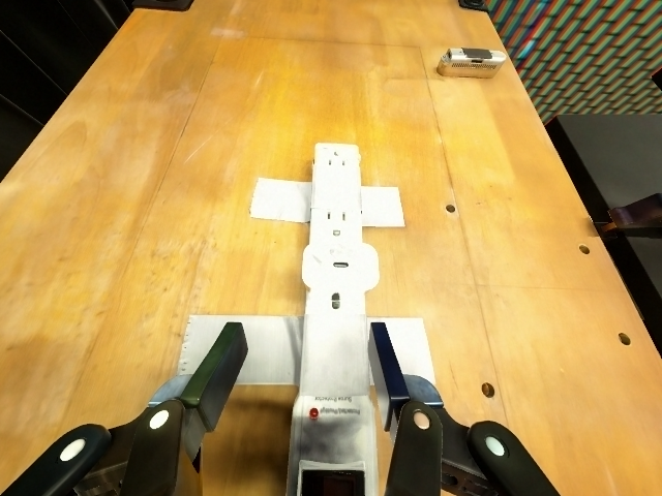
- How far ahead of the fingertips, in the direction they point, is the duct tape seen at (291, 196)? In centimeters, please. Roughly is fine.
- 13 centimeters from the fingertips.
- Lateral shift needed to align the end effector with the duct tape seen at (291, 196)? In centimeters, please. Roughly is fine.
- 3 centimeters to the left, approximately.
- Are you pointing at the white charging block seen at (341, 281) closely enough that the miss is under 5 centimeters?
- Yes
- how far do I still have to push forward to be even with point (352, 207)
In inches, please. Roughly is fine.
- 3 inches from the fingertips.
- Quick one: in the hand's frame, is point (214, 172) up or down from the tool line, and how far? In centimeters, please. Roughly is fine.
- It's 7 centimeters up in the gripper's frame.
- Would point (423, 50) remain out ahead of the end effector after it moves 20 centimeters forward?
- Yes
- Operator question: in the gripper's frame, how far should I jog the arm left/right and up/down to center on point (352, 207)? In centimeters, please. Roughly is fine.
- It's 3 centimeters to the right and 5 centimeters up in the gripper's frame.
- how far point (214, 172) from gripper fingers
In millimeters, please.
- Close to 196 millimeters.
